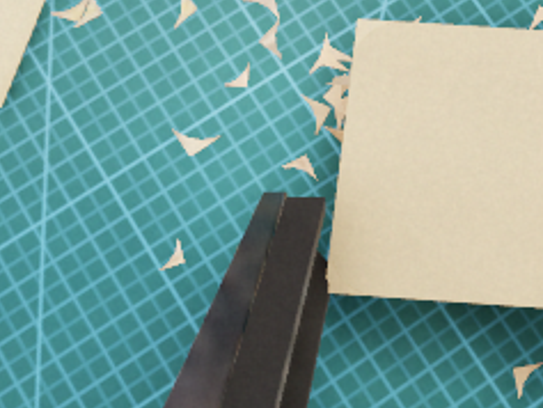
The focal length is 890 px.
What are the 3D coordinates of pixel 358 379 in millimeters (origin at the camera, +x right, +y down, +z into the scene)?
(21, 40, 208)

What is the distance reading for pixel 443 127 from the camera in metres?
0.18

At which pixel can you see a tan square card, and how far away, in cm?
(466, 216), 17.5 cm

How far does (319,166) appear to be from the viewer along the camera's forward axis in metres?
0.22

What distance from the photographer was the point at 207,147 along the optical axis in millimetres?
225

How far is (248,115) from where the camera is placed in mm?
225

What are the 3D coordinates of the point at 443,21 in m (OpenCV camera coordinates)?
(0.043, -0.046, 0.218)

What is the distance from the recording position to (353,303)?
211mm

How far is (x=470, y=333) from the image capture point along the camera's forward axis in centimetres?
20.4

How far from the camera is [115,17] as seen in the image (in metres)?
0.24

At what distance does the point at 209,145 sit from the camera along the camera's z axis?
22.5 cm
